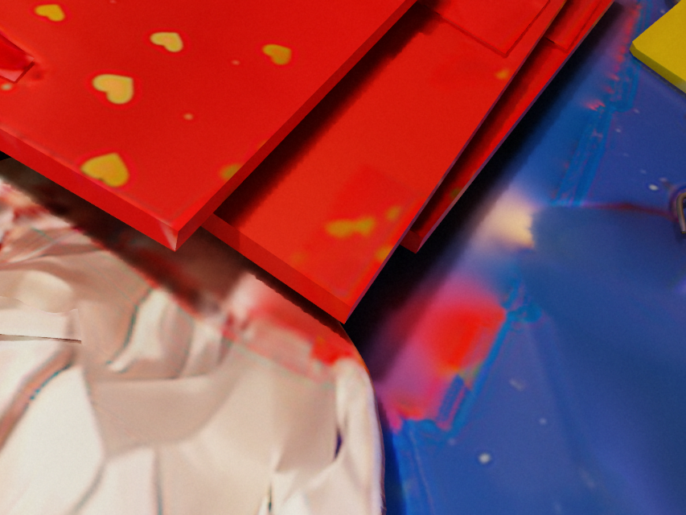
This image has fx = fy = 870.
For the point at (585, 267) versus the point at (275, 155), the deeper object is the point at (585, 267).
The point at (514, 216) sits 12.9 in from the camera.
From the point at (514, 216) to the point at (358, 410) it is 5.1 in.
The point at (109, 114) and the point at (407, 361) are 4.6 in apart.
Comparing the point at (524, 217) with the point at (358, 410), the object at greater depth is the point at (524, 217).
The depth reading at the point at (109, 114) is 8.9 in.
